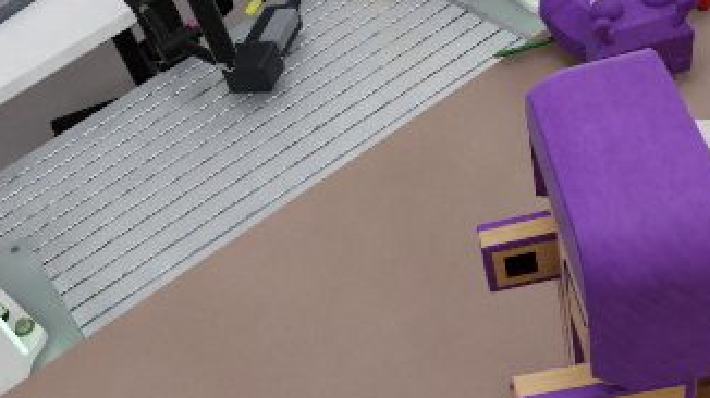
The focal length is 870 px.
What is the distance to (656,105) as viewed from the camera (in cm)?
30.9

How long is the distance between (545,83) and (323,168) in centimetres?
60.2

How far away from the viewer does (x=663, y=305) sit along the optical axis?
28.5 cm

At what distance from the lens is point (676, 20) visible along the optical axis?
636mm

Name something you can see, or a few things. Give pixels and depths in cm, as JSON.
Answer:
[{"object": "purple toy block", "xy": [606, 172], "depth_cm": 29.2}]

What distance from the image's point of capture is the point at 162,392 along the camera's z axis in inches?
22.88

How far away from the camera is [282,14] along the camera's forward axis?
108.8 cm

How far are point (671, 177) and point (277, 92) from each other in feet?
2.605

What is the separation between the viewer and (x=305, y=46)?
1099mm

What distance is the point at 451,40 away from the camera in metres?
1.032

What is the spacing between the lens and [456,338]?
556 mm

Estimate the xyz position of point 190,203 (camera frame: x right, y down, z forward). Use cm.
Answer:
(-17.9, 0.5, 93.9)

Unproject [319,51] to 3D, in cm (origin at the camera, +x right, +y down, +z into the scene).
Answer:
(-4.6, -17.9, 108.5)
